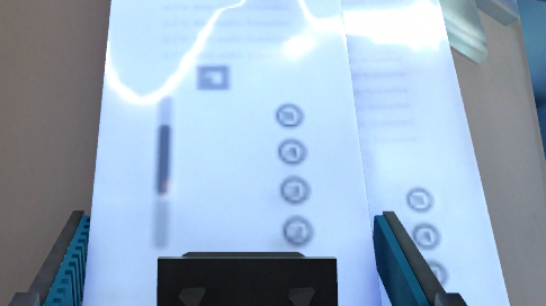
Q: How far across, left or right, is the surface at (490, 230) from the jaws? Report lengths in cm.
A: Approximately 9.1 centimetres to the right.
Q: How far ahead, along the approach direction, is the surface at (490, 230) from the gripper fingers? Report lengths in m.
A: 0.013 metres.
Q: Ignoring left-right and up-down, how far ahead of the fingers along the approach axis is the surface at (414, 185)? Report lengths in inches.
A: About 1.1 inches.
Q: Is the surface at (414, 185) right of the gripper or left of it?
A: For the surface at (414, 185), it's right.
